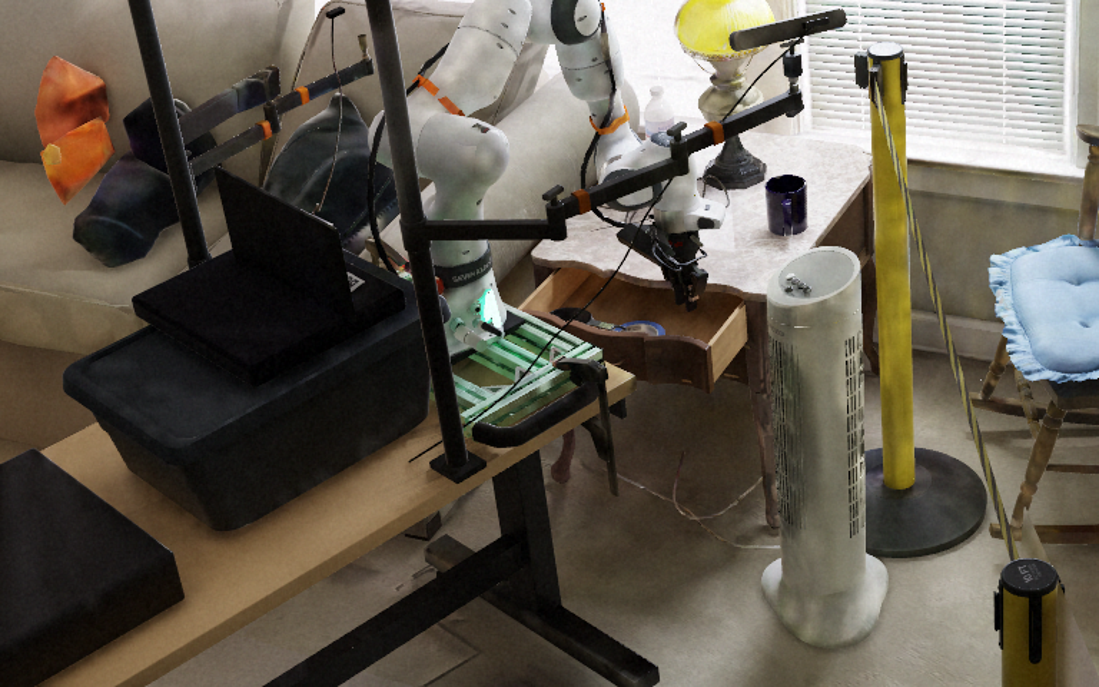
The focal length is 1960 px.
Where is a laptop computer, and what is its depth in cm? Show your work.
Position in the image: (301, 317)
Edges: (227, 370), (320, 218)
Size in pixels = sqrt((320 - 227)**2 + (370 - 218)**2) = 178 px
Actual size ~ 26.9 cm
Depth = focal length * actual size / size in pixels = 1960 * 26.9 / 178 = 296.2 cm
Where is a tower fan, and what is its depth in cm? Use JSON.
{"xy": [829, 470], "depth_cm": 353.4}
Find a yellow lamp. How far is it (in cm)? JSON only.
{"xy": [720, 79], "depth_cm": 399.4}
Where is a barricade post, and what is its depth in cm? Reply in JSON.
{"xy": [1021, 653], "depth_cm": 224.0}
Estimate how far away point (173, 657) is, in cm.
275.8
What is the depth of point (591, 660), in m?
3.58
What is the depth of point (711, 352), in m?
3.63
